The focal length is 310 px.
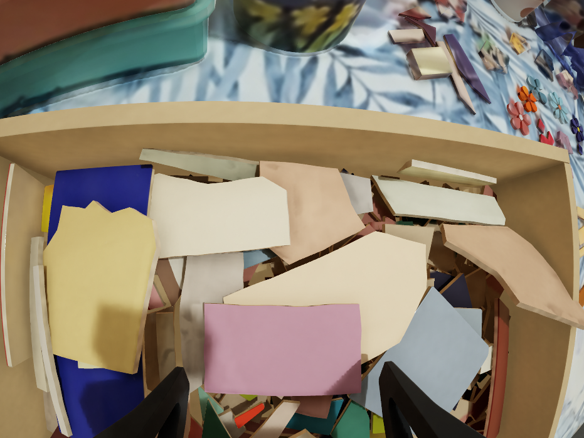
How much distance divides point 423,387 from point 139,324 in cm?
13.9

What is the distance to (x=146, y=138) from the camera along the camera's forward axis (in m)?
0.112

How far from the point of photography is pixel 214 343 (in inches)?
4.98

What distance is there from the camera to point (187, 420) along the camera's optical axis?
131 mm

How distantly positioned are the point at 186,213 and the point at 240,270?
3.6cm

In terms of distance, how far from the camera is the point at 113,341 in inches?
4.40

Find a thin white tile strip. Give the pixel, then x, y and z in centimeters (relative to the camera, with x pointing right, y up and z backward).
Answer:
[48,366], at (-12.8, -7.9, -11.5)

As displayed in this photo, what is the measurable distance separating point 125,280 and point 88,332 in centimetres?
3.6

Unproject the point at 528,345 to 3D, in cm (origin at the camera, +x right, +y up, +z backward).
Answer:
(16.2, -8.7, -15.7)

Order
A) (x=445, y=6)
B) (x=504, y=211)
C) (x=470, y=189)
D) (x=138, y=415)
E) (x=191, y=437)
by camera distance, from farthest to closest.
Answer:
(x=445, y=6) > (x=470, y=189) > (x=504, y=211) > (x=191, y=437) > (x=138, y=415)

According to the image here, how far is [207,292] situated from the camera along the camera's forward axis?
13.7cm

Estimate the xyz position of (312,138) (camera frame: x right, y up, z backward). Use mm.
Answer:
(8, 32, -122)

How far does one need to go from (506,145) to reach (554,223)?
0.072m

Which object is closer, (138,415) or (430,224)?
(138,415)

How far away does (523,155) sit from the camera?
0.430ft

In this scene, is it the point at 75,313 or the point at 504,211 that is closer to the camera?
the point at 75,313

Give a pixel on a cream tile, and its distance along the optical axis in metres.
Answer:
[393,271], 0.137 metres

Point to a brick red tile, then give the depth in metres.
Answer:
(492,418), 0.148 metres

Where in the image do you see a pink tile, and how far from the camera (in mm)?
(312, 360), 126 mm

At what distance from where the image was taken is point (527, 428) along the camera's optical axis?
137 millimetres

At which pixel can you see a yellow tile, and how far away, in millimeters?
(90, 250), 123 millimeters

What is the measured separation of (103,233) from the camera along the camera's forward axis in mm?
122
